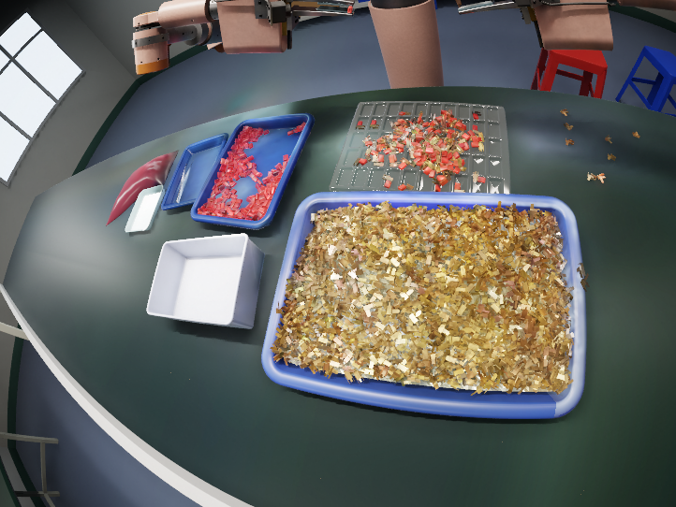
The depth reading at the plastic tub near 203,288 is 45.8 centimetres.
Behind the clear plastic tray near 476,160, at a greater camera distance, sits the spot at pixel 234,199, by 10.0 centimetres.
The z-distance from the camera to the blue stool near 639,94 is 84.9 centimetres.
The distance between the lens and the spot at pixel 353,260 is 34.9 centimetres.
